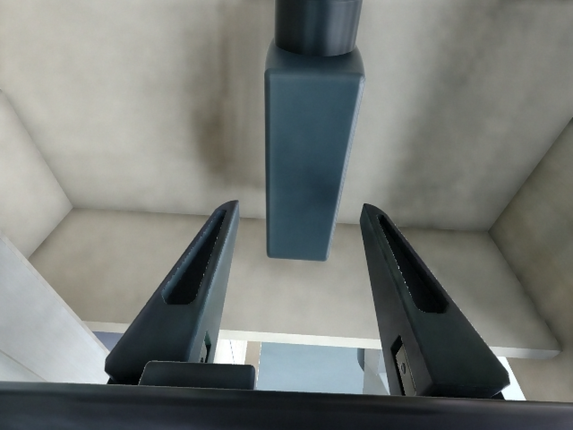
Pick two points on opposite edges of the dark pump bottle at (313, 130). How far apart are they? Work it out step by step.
Real size ≈ 3.4 cm
Opposite edges: (264, 130), (355, 130)
Size in the image = 355 - 264 = 91 px
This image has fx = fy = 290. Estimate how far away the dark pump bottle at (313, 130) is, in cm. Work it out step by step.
Depth = focal length * real size / size in the image = 290 * 3.4 / 91 = 10.8 cm
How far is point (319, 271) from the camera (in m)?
0.191
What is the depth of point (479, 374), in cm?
6.0
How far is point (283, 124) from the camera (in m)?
0.108
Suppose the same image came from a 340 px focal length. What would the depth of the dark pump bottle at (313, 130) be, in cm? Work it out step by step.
Depth = focal length * real size / size in the image = 340 * 3.4 / 91 = 12.7 cm
